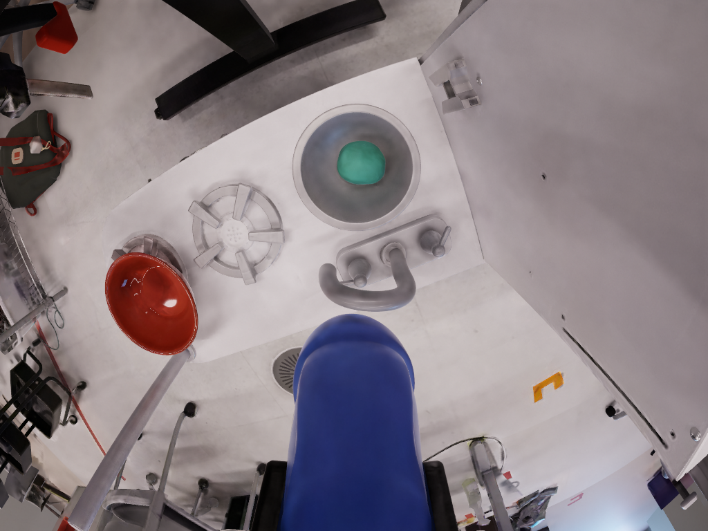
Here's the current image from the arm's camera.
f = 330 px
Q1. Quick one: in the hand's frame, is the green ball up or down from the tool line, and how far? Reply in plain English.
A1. Roughly 84 millimetres up.

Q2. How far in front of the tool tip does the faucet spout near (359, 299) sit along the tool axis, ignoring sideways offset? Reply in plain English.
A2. Around 194 millimetres forward.

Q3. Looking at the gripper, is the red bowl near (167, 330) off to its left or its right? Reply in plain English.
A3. I'm going with left.

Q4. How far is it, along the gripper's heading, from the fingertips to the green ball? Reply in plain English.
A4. The green ball is 360 millimetres ahead.

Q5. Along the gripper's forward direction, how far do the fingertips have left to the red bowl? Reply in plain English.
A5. 310 millimetres forward.

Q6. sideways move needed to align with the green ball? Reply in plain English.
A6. Roughly 2 millimetres to the right.

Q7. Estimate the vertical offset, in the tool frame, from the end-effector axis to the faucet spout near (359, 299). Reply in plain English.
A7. The gripper's vertical error to the faucet spout near (359, 299), expressed in its own frame, is 30 millimetres down.

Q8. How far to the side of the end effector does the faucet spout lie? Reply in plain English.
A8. Roughly 5 millimetres to the right for the faucet spout.

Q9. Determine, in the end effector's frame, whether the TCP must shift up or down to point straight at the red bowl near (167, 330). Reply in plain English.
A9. In gripper coordinates, the vertical direction toward the red bowl near (167, 330) is down.

